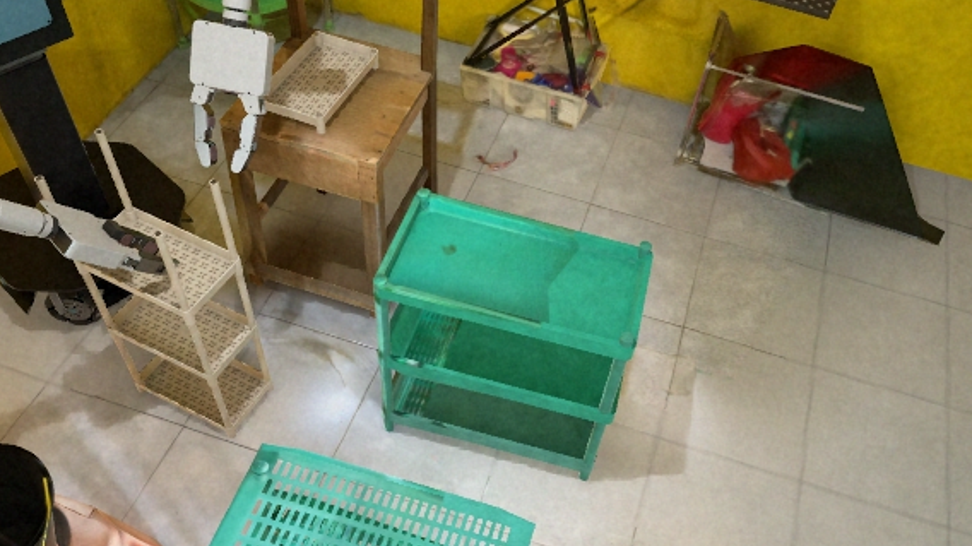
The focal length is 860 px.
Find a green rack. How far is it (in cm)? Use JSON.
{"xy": [536, 387], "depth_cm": 216.0}
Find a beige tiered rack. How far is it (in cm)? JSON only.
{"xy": [177, 377], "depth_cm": 239.1}
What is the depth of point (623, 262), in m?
2.048
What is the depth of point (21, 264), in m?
2.293
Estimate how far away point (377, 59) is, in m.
2.326
